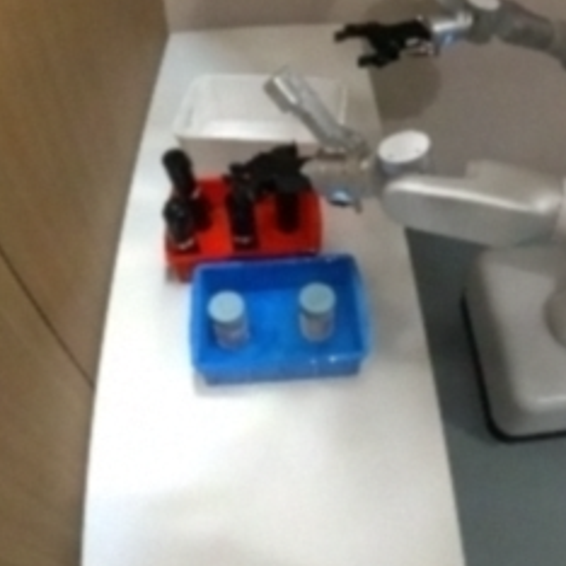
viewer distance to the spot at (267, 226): 988 mm
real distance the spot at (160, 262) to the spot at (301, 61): 657 mm
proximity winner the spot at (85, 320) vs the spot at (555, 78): the spot at (85, 320)
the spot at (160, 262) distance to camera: 957 mm
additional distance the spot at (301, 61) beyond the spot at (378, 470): 580 mm
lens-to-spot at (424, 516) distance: 686 mm
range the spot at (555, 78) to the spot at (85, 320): 1499 mm
